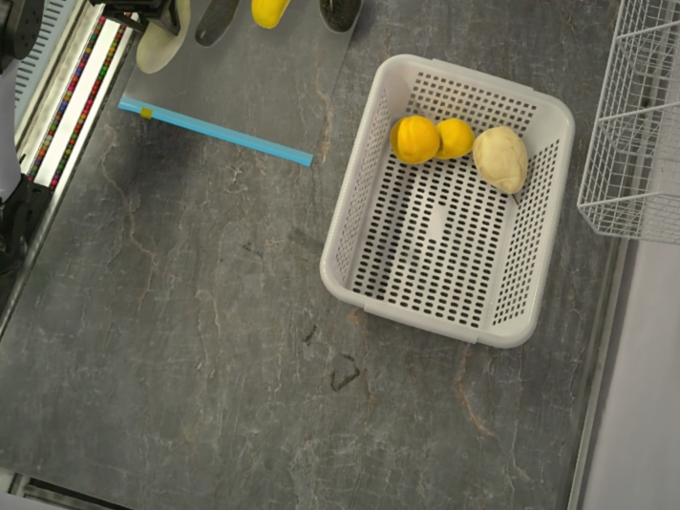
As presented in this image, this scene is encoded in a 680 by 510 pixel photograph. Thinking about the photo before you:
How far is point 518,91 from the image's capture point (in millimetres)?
1340

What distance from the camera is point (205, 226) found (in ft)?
4.395

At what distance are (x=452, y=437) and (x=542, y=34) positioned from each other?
61.1 cm

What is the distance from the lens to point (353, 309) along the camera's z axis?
1324 millimetres

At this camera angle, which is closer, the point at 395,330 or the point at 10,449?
the point at 10,449

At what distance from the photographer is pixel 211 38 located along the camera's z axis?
55.02 inches

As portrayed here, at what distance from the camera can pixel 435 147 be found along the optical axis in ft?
4.453

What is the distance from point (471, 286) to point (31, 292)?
1.830 feet

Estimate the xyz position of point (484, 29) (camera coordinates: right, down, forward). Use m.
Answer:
(0.210, -0.327, 1.496)

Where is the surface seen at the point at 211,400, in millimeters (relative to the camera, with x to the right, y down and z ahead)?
(-157, 177, 1262)

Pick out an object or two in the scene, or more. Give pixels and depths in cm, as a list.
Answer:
- black avocado (339, 1): 141.6 cm
- white wire basket (656, 195): 100.6 cm
- yellow lemon (451, 145): 136.7 cm
- yellow fruit (409, 148): 134.6 cm
- white plastic basket (547, 118): 135.8 cm
- cream-colored vegetable (499, 162): 134.4 cm

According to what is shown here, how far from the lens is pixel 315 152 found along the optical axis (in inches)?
54.93

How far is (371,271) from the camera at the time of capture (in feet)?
4.414

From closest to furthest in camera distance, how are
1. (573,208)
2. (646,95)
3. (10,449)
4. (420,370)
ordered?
(10,449)
(420,370)
(573,208)
(646,95)

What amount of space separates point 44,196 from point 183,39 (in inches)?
11.29

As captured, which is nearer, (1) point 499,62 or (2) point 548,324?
(2) point 548,324

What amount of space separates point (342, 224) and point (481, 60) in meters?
0.388

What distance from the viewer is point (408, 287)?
1.335 m
